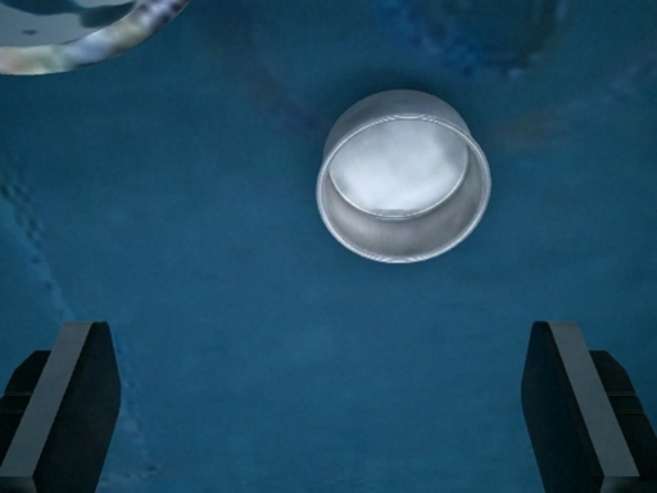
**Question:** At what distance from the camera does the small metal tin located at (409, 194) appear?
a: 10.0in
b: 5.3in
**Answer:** a: 10.0in

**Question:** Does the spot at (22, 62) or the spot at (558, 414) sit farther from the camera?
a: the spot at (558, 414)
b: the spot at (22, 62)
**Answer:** b: the spot at (22, 62)

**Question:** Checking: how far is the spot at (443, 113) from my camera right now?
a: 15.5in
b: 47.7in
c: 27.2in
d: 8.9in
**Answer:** d: 8.9in

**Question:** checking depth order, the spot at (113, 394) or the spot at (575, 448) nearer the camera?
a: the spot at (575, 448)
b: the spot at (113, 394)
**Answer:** a: the spot at (575, 448)

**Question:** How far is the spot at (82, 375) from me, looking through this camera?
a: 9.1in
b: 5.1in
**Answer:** b: 5.1in

